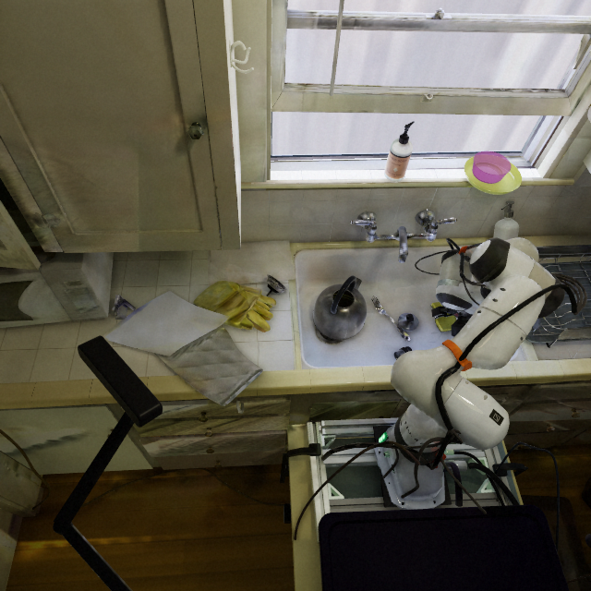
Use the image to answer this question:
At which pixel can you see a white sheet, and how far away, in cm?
[138,331], 147.4 cm

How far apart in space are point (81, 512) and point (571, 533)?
2.094 meters

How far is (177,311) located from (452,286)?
0.848m

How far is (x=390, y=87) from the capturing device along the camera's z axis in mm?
1337

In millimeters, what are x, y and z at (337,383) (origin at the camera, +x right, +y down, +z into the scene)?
(123, 259, 1412)

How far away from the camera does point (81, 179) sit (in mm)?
1032

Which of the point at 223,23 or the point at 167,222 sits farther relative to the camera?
the point at 167,222

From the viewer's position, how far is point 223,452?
185.4 centimetres

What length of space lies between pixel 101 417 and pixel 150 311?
36.8 centimetres

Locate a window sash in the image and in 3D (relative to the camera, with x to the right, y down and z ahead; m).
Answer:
(368, 102), at (0.206, -0.542, 1.346)

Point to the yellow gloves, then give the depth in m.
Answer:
[257,306], 1.520 m

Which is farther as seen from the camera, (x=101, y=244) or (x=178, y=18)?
(x=101, y=244)

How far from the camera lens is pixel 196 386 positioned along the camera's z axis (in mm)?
1368

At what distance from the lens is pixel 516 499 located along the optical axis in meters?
1.258

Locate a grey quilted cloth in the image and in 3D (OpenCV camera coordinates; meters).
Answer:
(222, 364), at (-0.216, 0.202, 1.411)

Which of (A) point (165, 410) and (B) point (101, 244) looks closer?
(B) point (101, 244)

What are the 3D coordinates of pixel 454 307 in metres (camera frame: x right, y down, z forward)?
(0.488, 0.035, 1.472)

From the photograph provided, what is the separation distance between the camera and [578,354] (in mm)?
1519

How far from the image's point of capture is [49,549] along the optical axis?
1.944 metres

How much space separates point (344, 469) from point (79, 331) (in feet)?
2.930

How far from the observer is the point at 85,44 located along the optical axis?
797mm
